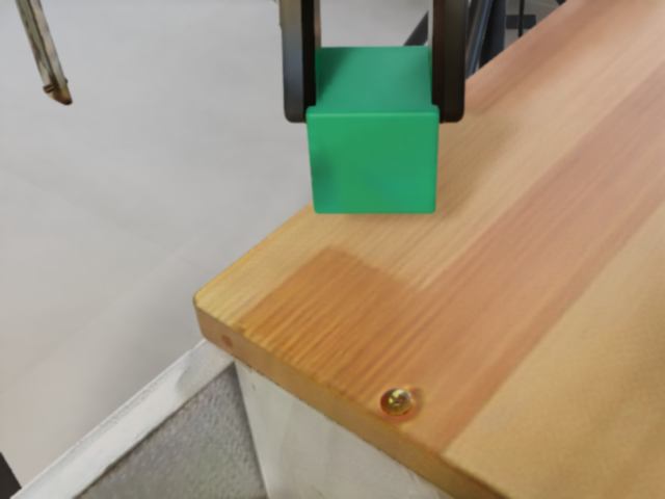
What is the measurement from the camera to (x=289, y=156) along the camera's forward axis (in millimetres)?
1249

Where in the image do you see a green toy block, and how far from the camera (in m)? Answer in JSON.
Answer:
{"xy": [360, 102], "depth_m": 0.197}

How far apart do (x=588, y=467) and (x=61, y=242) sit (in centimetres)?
105.3

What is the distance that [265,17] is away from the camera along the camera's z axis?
1.566 meters

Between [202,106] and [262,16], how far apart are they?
291 mm

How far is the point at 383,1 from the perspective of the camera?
5.160ft

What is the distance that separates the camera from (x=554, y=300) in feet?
0.687

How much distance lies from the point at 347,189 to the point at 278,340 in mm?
39

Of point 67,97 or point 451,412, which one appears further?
point 67,97

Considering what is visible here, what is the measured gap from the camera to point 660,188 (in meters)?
0.237

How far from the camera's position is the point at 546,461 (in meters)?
0.177

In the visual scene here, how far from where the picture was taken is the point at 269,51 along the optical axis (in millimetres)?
1474

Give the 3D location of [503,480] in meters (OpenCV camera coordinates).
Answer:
(0.033, 0.045, 0.175)

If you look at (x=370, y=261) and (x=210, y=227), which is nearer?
(x=370, y=261)

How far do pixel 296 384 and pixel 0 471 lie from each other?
1.712 feet

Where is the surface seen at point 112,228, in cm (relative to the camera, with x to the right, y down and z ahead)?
(-28.6, -2.8, 116.2)

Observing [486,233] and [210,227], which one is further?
[210,227]

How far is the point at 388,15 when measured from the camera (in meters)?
1.534
